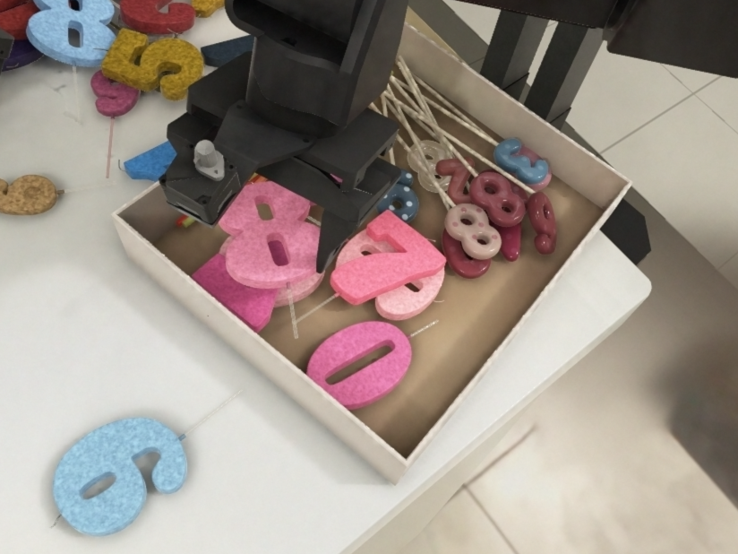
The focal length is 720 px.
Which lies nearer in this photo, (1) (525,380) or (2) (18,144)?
(1) (525,380)

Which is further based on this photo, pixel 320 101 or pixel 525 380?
pixel 525 380

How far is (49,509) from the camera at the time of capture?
429 mm

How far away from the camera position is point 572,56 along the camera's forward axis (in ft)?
3.290

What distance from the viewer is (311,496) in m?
0.448

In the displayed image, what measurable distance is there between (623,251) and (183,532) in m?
1.230

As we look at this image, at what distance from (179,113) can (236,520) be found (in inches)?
12.53

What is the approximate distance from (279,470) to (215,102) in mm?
222

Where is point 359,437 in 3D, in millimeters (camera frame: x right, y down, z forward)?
(-5, 97, 440)

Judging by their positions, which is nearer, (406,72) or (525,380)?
(525,380)

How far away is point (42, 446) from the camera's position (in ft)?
1.463

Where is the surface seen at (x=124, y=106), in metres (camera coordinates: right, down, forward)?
(-0.185, -0.130, 0.571)

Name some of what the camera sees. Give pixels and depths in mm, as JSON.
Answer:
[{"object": "hot pink number candle", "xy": [372, 385], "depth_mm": 474}, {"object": "light blue number candle", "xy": [124, 445], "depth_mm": 441}, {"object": "light pink number candle", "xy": [392, 306], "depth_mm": 505}]

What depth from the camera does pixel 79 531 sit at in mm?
420

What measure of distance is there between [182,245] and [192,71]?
0.495ft

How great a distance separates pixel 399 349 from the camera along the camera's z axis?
1.605 feet

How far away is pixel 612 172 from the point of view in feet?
1.824

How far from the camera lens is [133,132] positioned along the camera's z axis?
1.872 ft
